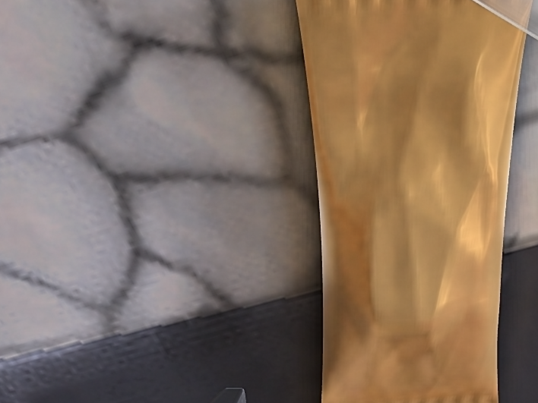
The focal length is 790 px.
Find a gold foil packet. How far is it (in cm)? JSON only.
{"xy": [406, 264], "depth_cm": 12.1}
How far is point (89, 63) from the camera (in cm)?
11.9
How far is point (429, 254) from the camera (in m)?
0.12
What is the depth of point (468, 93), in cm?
11.4
